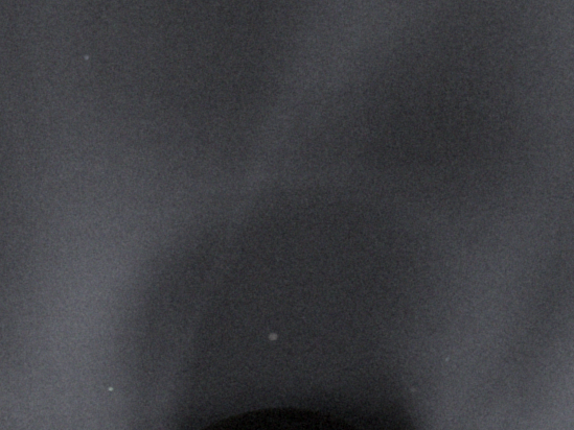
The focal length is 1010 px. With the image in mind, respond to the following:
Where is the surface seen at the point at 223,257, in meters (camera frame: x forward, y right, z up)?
(0.160, -0.010, -0.007)

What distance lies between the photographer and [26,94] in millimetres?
145

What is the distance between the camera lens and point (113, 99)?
14.6 centimetres

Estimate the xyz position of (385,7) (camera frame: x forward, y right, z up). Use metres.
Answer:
(0.140, 0.014, 0.029)

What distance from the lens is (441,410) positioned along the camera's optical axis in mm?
176

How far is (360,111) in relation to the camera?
0.485 ft

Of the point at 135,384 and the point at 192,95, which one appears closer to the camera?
the point at 192,95

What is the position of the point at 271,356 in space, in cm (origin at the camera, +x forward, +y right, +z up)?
(16.9, -0.3, -2.3)

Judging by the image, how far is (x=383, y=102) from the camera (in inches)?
5.80

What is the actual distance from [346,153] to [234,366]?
1.69 inches

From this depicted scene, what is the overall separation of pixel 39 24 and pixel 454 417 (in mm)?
96

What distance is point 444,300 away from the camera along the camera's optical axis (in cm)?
16.5

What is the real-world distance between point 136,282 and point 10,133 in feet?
0.101

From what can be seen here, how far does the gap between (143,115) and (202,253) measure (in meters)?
0.025

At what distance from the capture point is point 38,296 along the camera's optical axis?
162mm

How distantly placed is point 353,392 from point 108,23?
0.247ft

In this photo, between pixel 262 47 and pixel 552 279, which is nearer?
pixel 262 47

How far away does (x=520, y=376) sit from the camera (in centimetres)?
17.3

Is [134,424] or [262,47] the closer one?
[262,47]

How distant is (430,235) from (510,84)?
28 millimetres

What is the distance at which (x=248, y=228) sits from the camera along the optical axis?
15.7 cm
